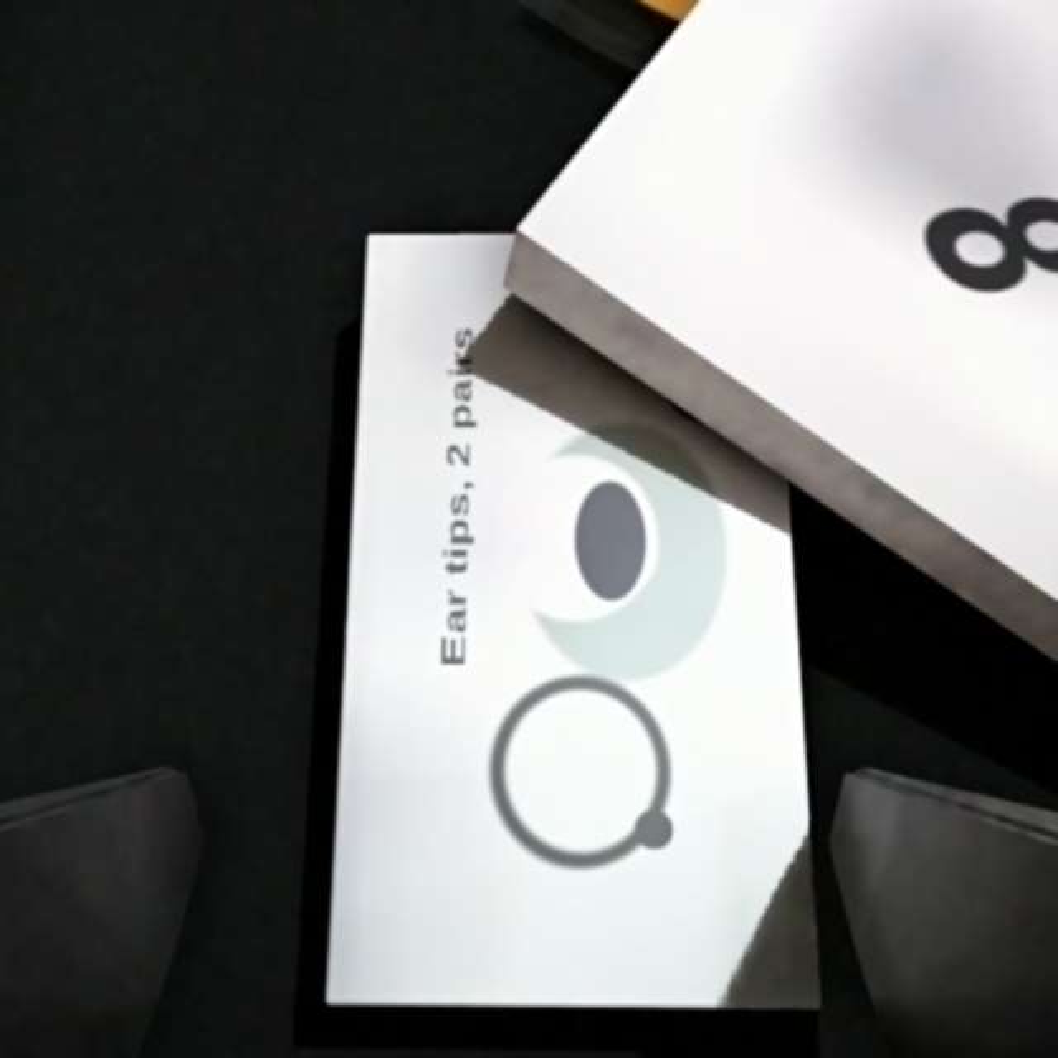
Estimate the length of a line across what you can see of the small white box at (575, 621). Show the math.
Real size ≈ 4.9 cm
Edge pixels: (347, 619), (796, 623)
Apparent size = √((796 - 347)² + (623 - 619)²) = 449 px
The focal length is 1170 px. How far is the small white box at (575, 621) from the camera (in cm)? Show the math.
Distance = focal length · real size / apparent size = 1170 · 4.9 / 449 = 12.8 cm
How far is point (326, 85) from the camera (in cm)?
16.7
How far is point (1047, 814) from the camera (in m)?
0.09
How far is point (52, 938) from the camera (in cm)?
8.8
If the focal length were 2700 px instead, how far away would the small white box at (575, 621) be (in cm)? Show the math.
Distance = focal length · real size / apparent size = 2700 · 4.9 / 449 = 29.5 cm
